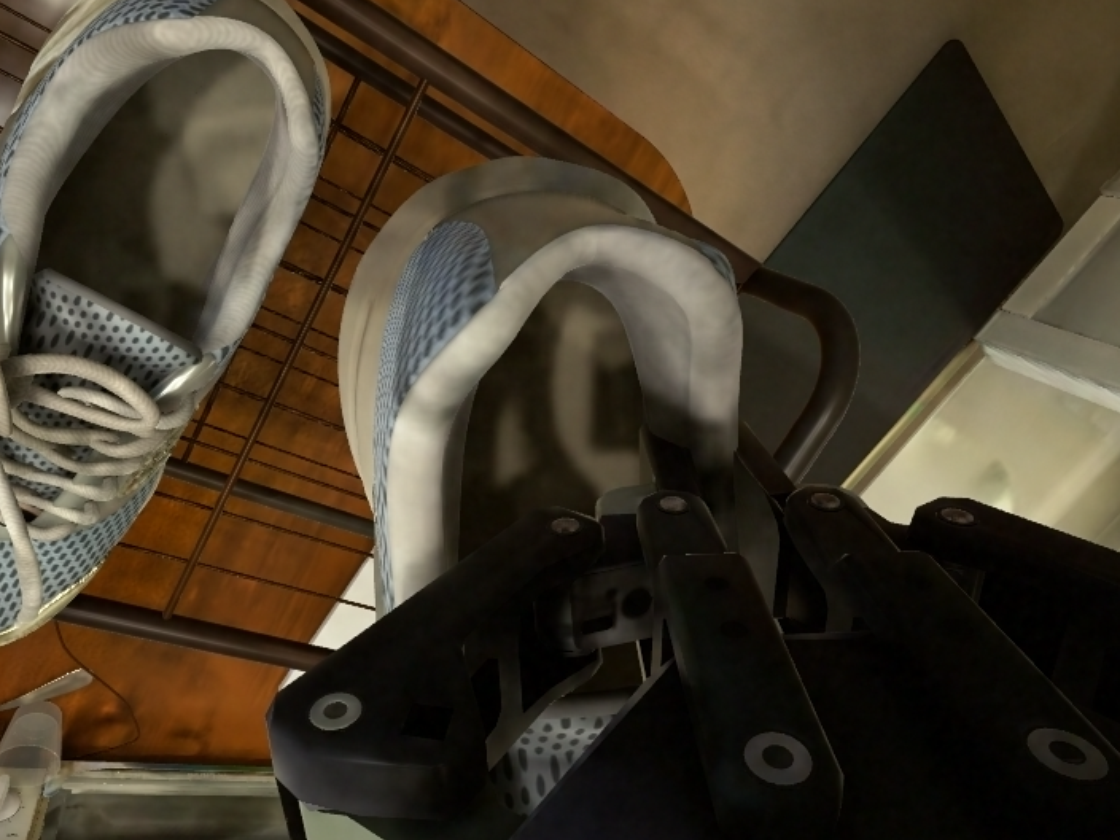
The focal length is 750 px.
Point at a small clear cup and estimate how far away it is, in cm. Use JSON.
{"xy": [19, 764], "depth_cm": 68.0}
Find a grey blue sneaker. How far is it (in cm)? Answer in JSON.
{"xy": [35, 349], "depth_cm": 20.5}
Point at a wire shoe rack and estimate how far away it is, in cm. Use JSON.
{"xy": [88, 611], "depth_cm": 34.3}
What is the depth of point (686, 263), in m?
0.120
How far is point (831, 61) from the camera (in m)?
1.545
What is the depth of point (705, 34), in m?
1.437
